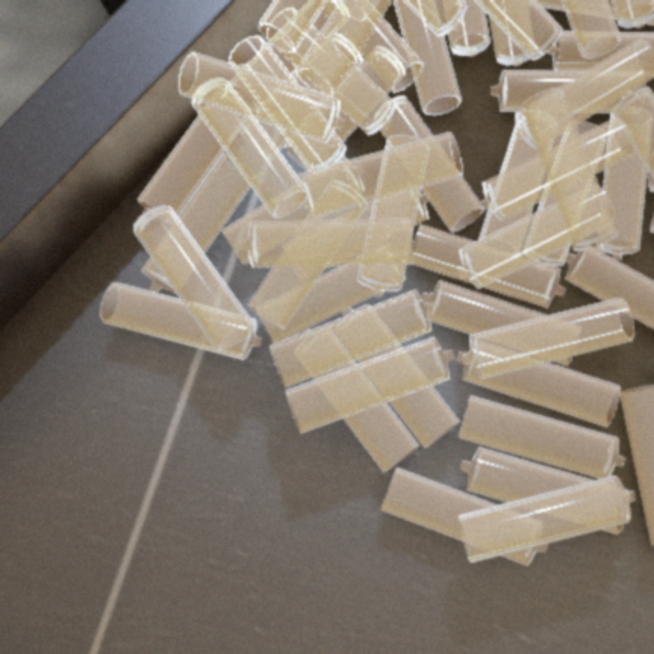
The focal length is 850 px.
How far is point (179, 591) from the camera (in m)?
0.27
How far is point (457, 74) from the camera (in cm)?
31.4
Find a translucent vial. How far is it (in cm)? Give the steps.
Position in the image: (488, 533)
Edges: (463, 539), (635, 495)
Span in the image = √((635 - 463)² + (539 - 495)²) = 178 px
True span ≈ 5.4 cm
Depth = focal length · true span / span in the image = 850 · 5.4 / 178 = 25.8 cm
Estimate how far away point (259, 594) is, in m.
0.27
